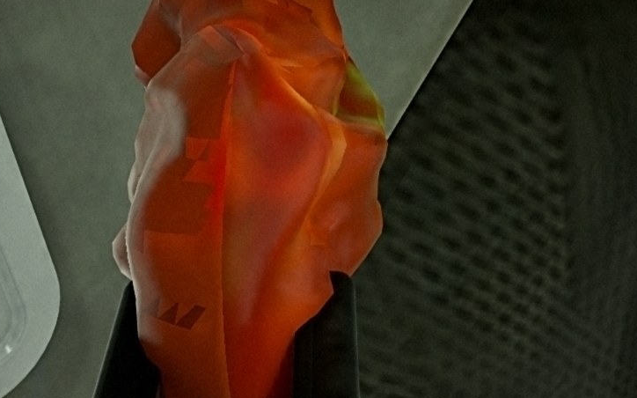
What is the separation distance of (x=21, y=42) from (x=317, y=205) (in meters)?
0.181

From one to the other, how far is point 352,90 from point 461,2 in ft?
0.910

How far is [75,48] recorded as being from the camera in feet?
0.938

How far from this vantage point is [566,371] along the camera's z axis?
2.209 feet

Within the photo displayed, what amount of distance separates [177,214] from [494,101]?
44.5cm

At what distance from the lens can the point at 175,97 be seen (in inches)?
3.58

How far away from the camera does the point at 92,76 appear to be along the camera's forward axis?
294mm

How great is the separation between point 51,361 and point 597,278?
404 millimetres

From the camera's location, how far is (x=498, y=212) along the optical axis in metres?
0.535

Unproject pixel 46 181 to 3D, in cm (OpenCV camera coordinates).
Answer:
(-7.6, -0.5, 29.6)

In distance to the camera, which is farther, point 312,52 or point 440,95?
point 440,95

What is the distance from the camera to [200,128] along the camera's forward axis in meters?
0.086

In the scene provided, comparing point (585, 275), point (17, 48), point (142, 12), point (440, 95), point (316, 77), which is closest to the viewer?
point (316, 77)

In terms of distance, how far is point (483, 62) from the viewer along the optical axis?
51.5 centimetres

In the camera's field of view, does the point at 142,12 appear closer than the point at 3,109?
No

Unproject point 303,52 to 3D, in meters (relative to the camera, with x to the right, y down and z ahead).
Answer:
(-0.002, -0.017, 0.124)

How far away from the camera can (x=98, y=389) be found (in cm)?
10.2
